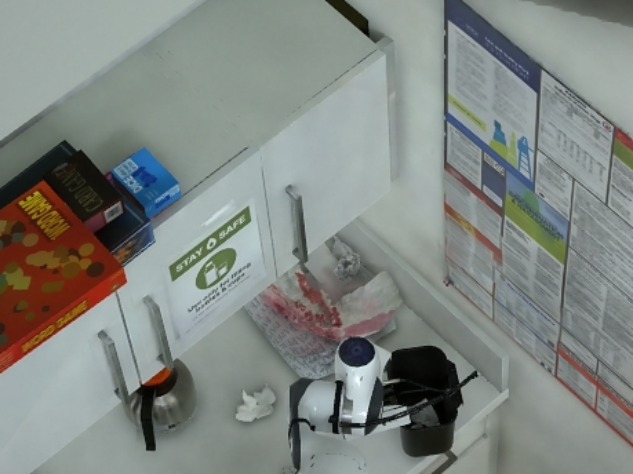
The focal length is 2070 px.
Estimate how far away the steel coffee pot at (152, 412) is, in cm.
439.2
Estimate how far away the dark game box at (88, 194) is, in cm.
358.3
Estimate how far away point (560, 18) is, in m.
3.24
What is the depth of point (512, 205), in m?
3.81
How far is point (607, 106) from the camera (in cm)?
329.5
